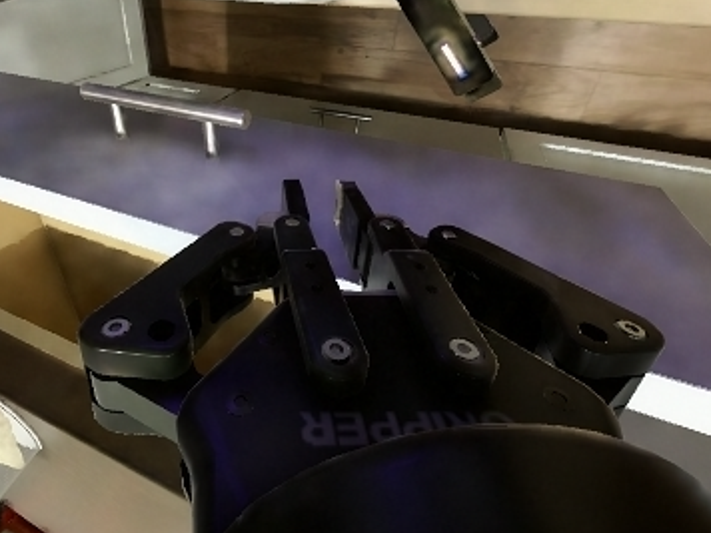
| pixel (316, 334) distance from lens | 8.1 cm |
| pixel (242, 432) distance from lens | 6.8 cm |
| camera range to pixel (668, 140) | 92.8 cm |
